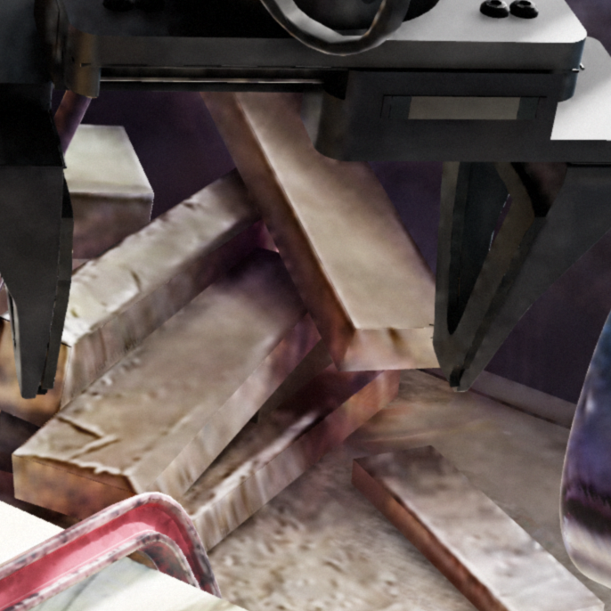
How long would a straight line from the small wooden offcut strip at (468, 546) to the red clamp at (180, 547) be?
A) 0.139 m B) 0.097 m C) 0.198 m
A) 0.139 m
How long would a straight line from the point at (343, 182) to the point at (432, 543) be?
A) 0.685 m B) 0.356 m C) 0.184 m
C) 0.184 m
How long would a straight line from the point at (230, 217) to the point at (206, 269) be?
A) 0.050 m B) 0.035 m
B) 0.035 m
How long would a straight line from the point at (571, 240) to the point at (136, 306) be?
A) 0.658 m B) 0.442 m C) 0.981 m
B) 0.442 m
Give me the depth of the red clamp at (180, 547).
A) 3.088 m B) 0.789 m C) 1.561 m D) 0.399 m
B) 0.789 m
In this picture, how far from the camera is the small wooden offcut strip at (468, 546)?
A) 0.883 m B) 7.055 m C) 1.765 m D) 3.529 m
A) 0.883 m
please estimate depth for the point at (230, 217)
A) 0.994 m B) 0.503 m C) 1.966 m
A) 0.994 m
